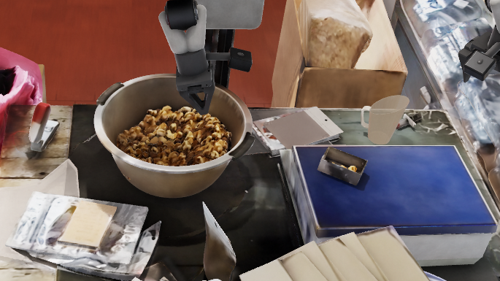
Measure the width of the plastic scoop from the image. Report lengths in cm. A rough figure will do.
Approx. 8 cm.
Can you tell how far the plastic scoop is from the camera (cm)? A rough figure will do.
Approx. 165 cm.
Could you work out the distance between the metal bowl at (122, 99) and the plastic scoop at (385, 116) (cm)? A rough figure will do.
Approx. 55 cm.
